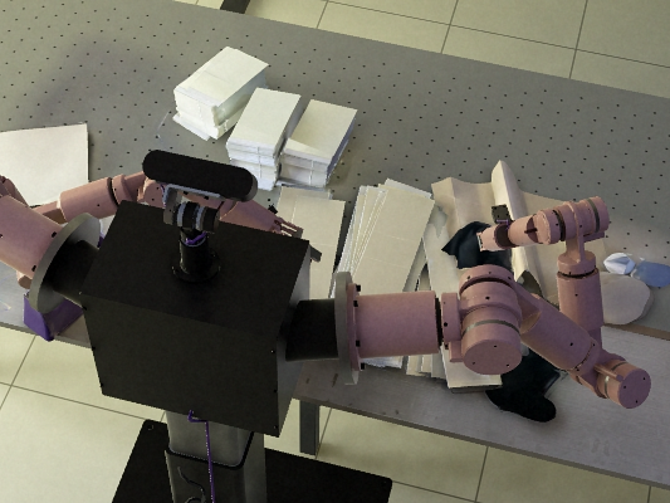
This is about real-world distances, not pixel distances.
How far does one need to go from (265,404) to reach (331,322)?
171mm

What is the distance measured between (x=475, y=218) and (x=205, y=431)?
0.777 m

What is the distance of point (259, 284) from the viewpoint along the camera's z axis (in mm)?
1867

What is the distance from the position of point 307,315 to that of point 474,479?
142.6 cm

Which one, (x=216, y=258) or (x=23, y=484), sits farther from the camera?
(x=23, y=484)

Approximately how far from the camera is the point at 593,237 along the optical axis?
82.06 inches

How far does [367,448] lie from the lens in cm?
325.0

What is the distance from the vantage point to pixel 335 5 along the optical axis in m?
4.207

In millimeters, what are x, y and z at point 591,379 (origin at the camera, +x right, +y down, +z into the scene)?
(404, 201, 2084)

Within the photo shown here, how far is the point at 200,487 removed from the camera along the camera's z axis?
2.228 metres

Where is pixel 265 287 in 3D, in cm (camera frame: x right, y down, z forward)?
(-9.8, 5.1, 186.5)

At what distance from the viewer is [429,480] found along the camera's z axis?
3200 millimetres

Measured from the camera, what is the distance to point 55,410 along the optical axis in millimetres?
3296

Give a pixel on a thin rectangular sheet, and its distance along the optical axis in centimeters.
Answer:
[360, 210], 261.6 centimeters

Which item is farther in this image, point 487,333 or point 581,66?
point 581,66

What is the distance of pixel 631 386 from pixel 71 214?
3.261 ft

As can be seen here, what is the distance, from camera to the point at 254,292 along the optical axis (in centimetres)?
185.9

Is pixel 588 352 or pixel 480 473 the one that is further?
pixel 480 473
